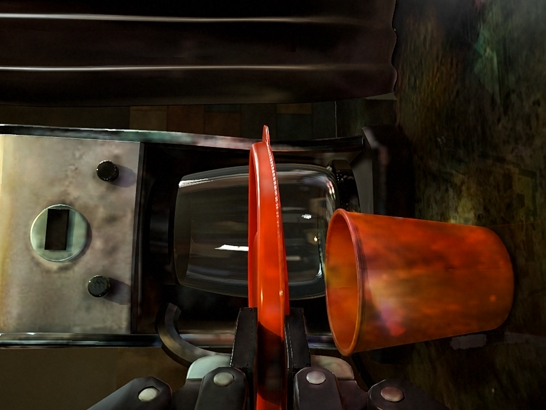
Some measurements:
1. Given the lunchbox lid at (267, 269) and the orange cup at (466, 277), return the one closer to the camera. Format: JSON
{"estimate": "lunchbox lid"}
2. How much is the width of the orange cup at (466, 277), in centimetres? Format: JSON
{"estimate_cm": 6.3}
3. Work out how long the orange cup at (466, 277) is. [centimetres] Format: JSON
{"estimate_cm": 10.6}
